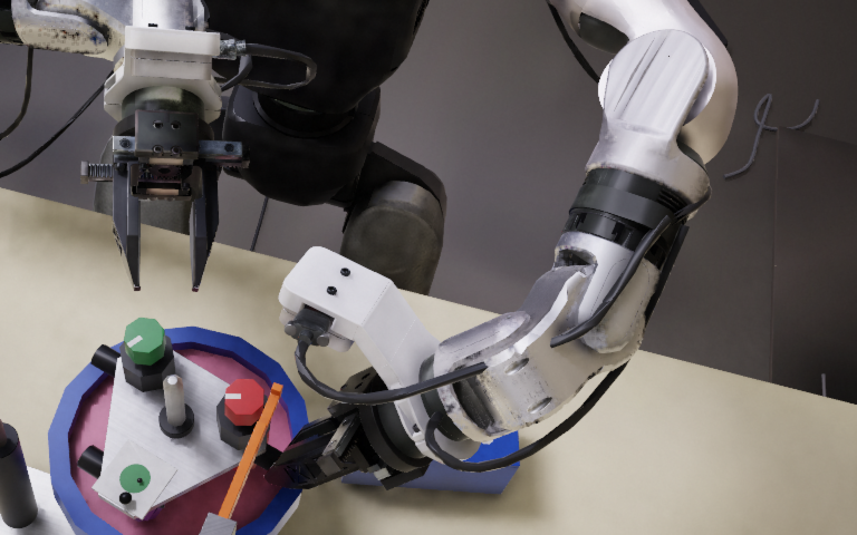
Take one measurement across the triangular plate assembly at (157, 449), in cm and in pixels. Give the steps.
True span ≈ 9.6 cm
Opposite edges: (128, 516), (196, 364)
Span in the image = sqrt((196 - 128)^2 + (516 - 364)^2) = 167 px
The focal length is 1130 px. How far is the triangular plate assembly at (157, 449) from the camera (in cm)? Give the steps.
Distance from the camera = focal length * true span / span in the image = 1130 * 9.6 / 167 = 65.0 cm
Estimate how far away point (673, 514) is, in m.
0.833
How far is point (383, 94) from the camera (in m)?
2.017
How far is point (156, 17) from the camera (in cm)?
68.8
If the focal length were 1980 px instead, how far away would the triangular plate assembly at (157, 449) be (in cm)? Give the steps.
Distance from the camera = focal length * true span / span in the image = 1980 * 9.6 / 167 = 113.8 cm
